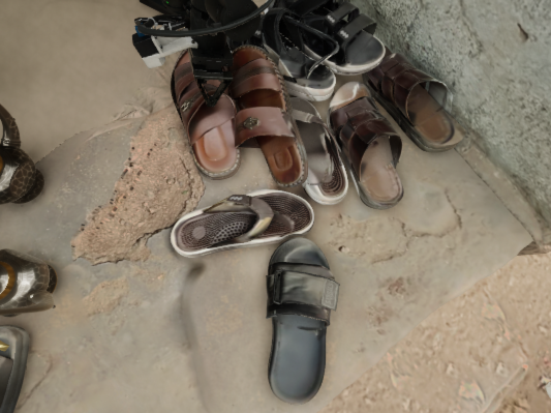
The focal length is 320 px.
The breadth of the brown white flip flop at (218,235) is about 10 cm.
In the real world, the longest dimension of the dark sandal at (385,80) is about 24 cm.
